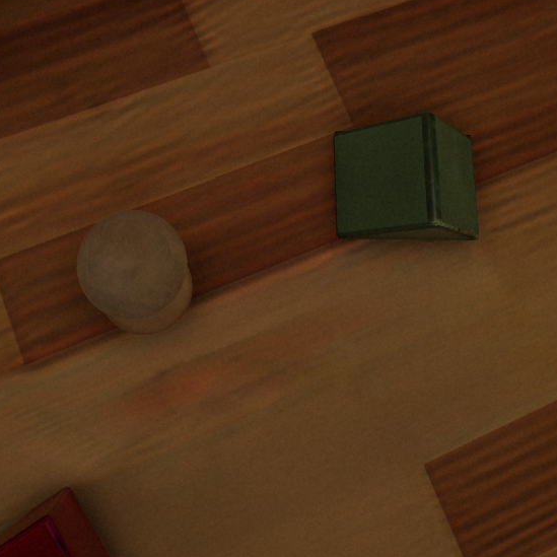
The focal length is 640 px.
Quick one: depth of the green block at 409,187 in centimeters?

16.4 cm.

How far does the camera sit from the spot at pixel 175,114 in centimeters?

17.3 cm.

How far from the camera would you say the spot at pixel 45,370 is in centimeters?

16.1 cm.

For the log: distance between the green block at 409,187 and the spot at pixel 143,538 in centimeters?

10.8 cm.

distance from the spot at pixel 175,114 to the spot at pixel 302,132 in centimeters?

3.6 cm.

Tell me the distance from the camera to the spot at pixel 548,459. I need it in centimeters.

18.0 cm.

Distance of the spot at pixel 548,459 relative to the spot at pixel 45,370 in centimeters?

13.2 cm.

